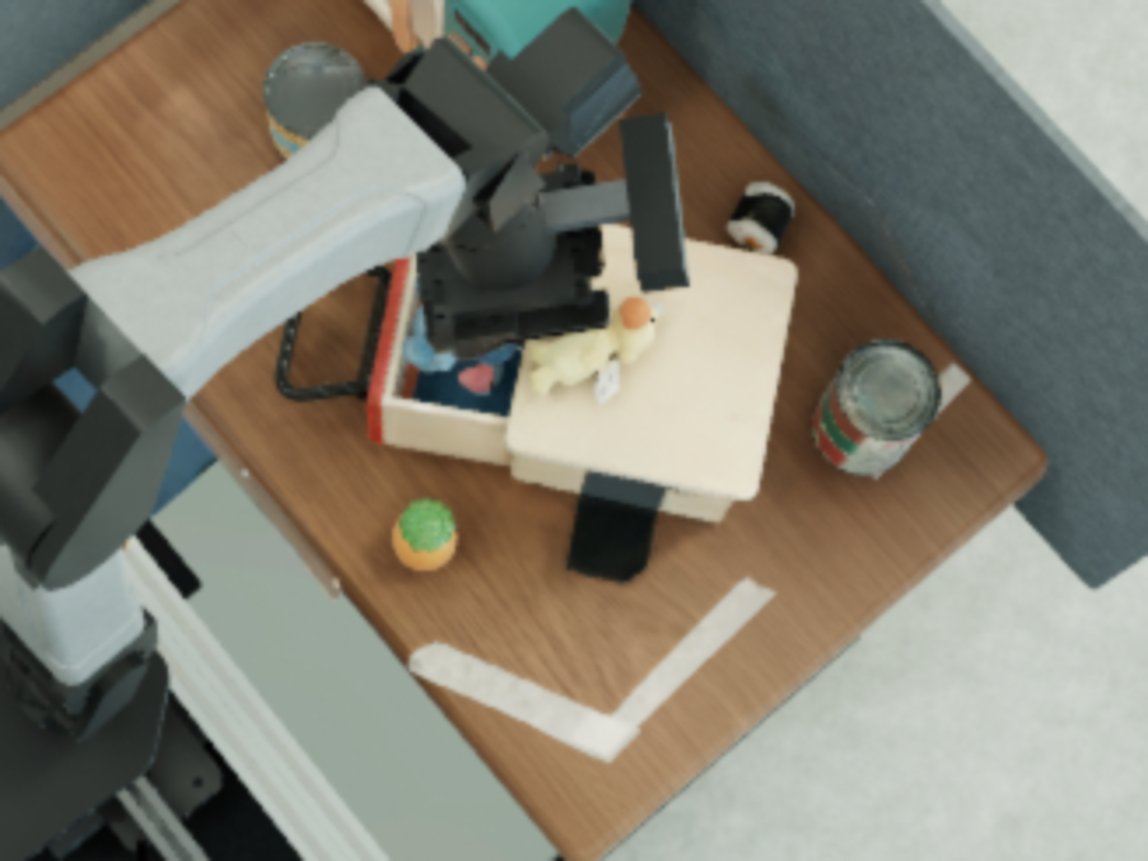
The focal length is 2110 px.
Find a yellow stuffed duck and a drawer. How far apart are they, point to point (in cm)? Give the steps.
Yellow stuffed duck: pixel (624, 327), depth ≈ 119.6 cm
Drawer: pixel (386, 355), depth ≈ 122.7 cm
Difference in the image plane ≈ 13.8 cm
Depth difference = 122.7 − 119.6 = 3.1 cm
Total distance = √(difference in the image plane² + depth difference²) = √(13.8² + 3.1²) = 14.1 cm
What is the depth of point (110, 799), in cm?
123.4
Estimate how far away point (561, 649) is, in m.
1.271
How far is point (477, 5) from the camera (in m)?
1.220
